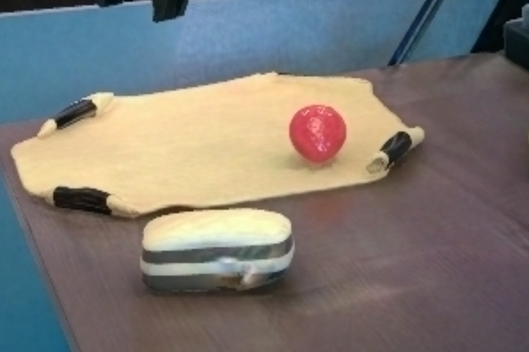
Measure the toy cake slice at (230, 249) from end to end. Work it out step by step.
Actual size ≈ 9.1 cm
Opposite edges: (142, 249), (294, 249)
Apparent size = 294 - 142 = 152 px
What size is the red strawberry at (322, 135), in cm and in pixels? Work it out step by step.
Actual size ≈ 4.1 cm
Opposite edges: (298, 112), (339, 152)
Apparent size = √((339 - 298)² + (152 - 112)²) = 57 px
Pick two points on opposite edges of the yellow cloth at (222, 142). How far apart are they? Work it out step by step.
Actual size ≈ 29.7 cm
Opposite edges: (16, 168), (401, 121)
Apparent size = √((401 - 16)² + (168 - 121)²) = 388 px
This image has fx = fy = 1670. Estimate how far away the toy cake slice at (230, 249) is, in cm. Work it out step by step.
Distance from the camera = focal length · actual size / apparent size = 1670 · 9.1 / 152 = 100.0 cm
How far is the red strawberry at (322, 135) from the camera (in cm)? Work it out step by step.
Distance from the camera = focal length · actual size / apparent size = 1670 · 4.1 / 57 = 120.1 cm
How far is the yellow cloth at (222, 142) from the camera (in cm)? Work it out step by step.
Distance from the camera = focal length · actual size / apparent size = 1670 · 29.7 / 388 = 127.8 cm
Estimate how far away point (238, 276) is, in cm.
98.9
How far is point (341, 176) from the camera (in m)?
1.17
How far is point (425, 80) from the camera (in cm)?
139.7
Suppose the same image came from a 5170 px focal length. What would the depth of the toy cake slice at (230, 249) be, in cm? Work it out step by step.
Distance from the camera = focal length · actual size / apparent size = 5170 · 9.1 / 152 = 309.5 cm
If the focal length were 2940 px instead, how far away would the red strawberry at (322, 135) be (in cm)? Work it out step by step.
Distance from the camera = focal length · actual size / apparent size = 2940 · 4.1 / 57 = 211.5 cm
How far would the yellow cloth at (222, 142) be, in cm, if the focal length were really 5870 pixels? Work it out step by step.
Distance from the camera = focal length · actual size / apparent size = 5870 · 29.7 / 388 = 449.3 cm
